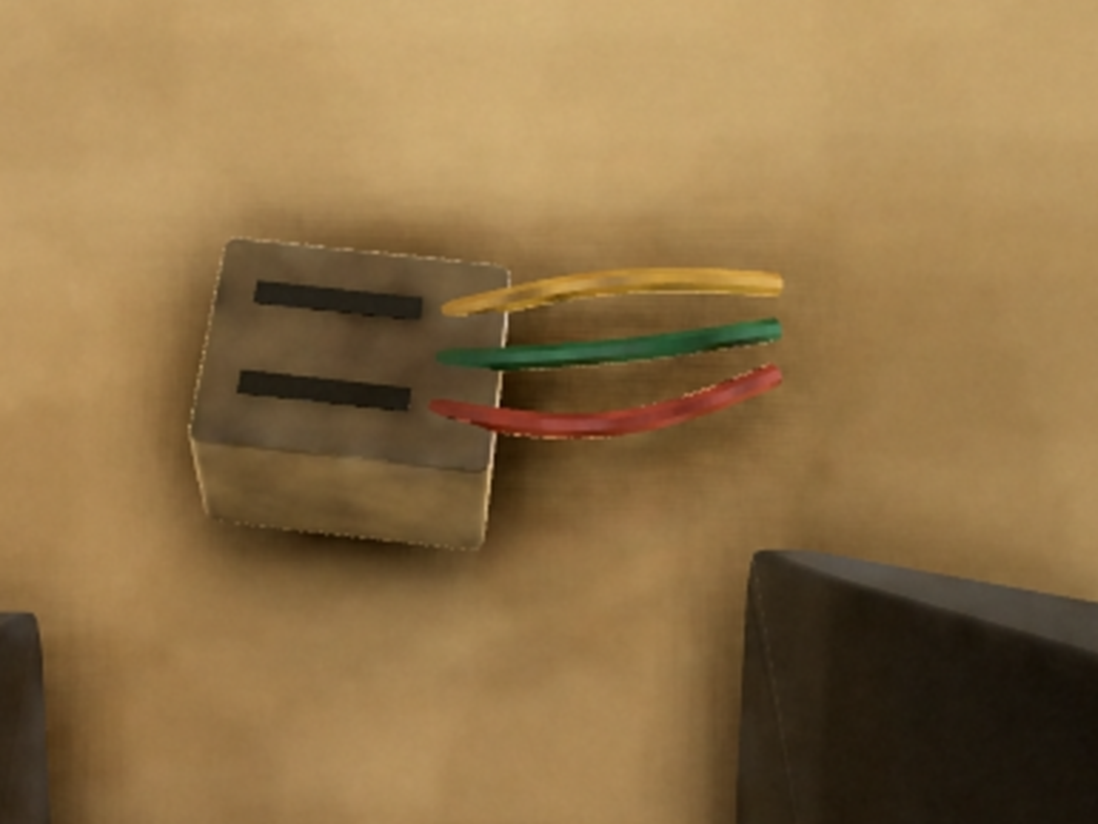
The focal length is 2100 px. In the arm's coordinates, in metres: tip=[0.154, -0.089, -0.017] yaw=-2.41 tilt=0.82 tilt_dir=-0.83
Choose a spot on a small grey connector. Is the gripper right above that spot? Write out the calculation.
Small grey connector: at (295, 366)
Spot straight below the gripper: (394, 752)
Error right in the picture ~ -0.005 m
Error up in the picture ~ 0.015 m
Picture right, in the arm's axes = (cos(yaw), sin(yaw)) = (cos(-2.41), sin(-2.41)) = (-0.744, -0.668)
Picture up, in the arm's axes = (-sin(yaw), cos(yaw)) = (0.668, -0.744)
Move = error right * picture right + error up * picture up = -0.005 * (-0.744, -0.668) + 0.015 * (0.668, -0.744) = (0.014, -0.008) m
New position = tip + move = (0.154, -0.089) + (0.014, -0.008) = (0.168, -0.097) m
Length of the move = sqrt(0.014**2 + (-0.008)**2) = 0.016 m
Lined up (within 0.02 m)? 0.016 < 0.02, so yes
